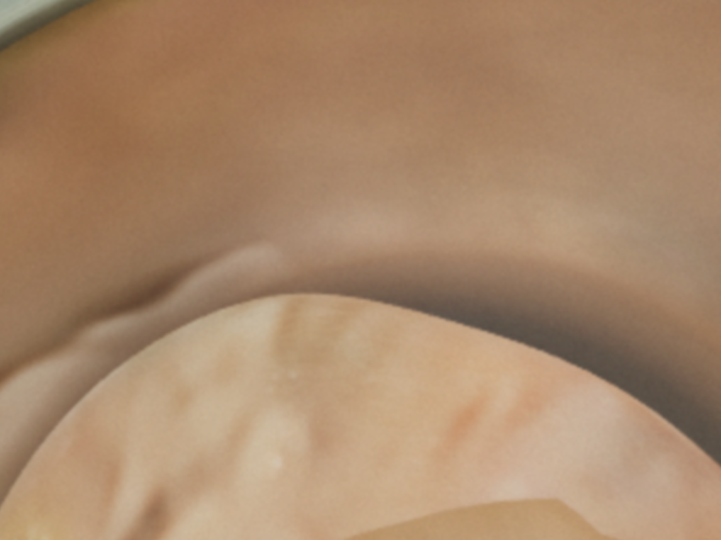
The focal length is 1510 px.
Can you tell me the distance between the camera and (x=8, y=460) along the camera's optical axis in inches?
7.47

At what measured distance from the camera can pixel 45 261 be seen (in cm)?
17.3

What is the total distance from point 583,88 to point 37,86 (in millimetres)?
60

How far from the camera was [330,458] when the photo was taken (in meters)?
0.179

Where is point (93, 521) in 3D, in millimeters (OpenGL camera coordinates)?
(-32, -30, -182)

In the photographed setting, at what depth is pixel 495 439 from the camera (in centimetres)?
18.1

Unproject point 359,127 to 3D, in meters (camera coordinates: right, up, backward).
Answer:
(0.000, 0.017, -0.177)

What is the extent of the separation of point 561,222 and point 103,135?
63 mm

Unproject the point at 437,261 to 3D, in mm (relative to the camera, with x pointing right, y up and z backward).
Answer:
(10, 1, -204)

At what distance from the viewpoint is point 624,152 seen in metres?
0.178

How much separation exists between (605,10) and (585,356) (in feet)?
0.210

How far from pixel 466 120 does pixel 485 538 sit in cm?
8.4

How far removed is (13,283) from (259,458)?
0.116ft

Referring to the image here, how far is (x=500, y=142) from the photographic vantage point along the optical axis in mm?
181

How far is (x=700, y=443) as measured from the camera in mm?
205

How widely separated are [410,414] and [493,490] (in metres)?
0.014

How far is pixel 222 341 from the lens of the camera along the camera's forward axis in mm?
191

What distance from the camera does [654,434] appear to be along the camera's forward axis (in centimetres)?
18.8
